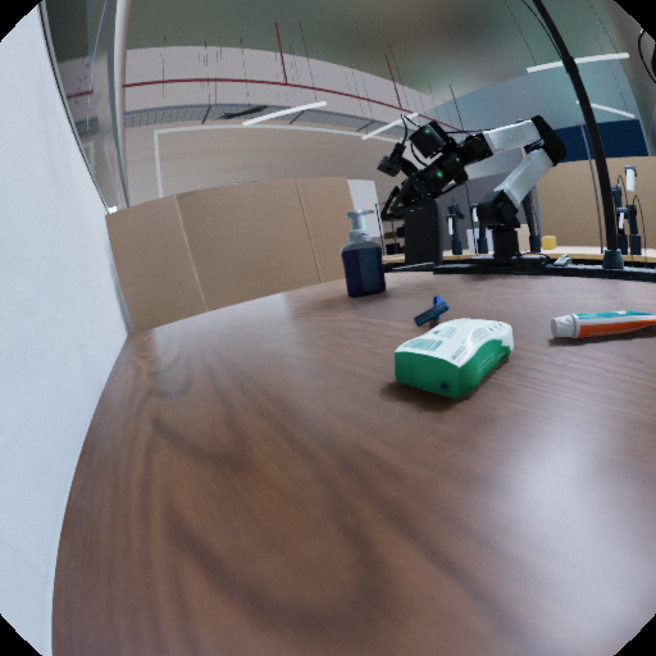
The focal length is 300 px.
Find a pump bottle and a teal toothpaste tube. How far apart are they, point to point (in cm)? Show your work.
Pump bottle: at (365, 260), depth: about 55.7 cm
Teal toothpaste tube: at (613, 320), depth: about 17.7 cm
Difference across the image: about 21.4 cm
Depth difference = 55.7 - 17.7 = 38.0 cm
Total distance = sqrt(difference across the image^2 + depth difference^2) = sqrt(21.4^2 + 38.0^2) = 43.6 cm
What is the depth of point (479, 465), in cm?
10.9
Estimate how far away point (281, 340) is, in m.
0.369
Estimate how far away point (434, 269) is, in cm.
73.9
